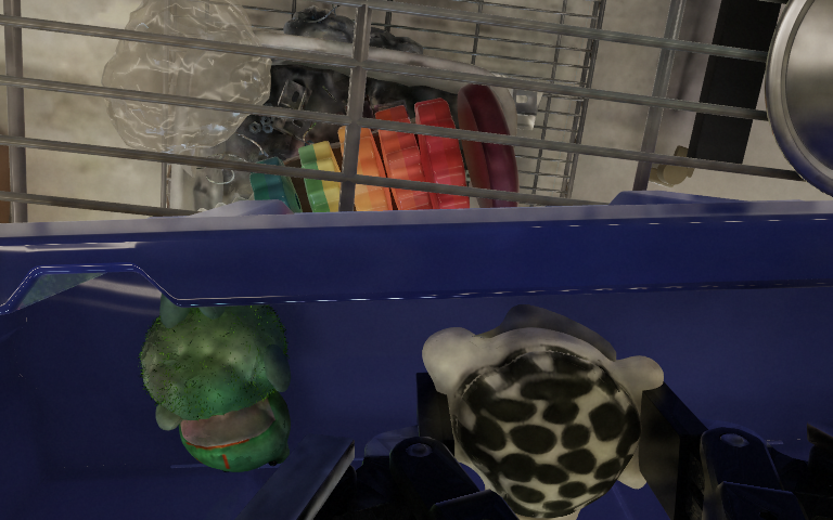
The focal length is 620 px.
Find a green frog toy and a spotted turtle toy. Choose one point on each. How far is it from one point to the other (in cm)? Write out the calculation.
Green frog toy: pixel (241, 401), depth: about 20.3 cm
Spotted turtle toy: pixel (558, 412), depth: about 14.2 cm
Offset in the image plane: about 9.1 cm
Depth offset = 20.3 - 14.2 = 6.1 cm
Total distance = sqrt(offset in the image plane^2 + depth offset^2) = sqrt(9.1^2 + 6.1^2) = 11.0 cm
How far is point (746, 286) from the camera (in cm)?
9.6
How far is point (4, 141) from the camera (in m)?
0.215
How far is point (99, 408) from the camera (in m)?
0.229
